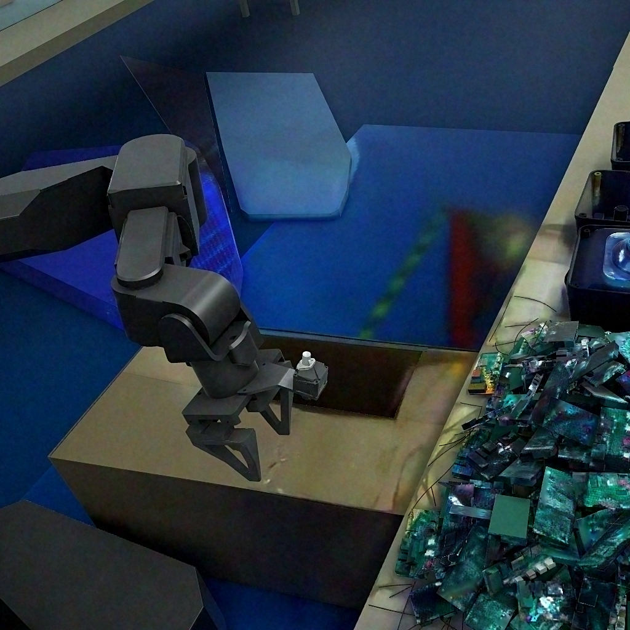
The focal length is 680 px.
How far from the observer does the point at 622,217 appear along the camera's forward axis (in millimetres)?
976

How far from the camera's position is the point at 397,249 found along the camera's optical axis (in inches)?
95.55

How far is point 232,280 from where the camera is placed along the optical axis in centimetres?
230.2

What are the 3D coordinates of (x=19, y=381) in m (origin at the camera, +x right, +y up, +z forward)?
(-0.985, -0.223, 2.255)

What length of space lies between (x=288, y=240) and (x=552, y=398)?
6.547 feet

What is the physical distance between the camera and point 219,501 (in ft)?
4.298

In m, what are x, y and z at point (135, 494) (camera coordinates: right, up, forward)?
(-0.372, -0.373, 1.401)

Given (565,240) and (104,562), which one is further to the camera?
(104,562)

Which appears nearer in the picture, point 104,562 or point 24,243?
point 24,243

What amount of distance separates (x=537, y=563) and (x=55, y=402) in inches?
71.80

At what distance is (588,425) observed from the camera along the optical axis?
674mm

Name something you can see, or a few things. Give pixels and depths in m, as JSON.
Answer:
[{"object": "loose circuit board", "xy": [530, 559], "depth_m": 0.637}]

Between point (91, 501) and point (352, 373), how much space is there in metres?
0.650

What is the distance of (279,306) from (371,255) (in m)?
0.393

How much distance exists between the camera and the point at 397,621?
67.2cm

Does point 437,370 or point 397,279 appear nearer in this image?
point 437,370

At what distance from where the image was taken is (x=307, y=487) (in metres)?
1.215

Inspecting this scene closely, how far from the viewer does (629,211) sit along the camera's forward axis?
3.546 feet
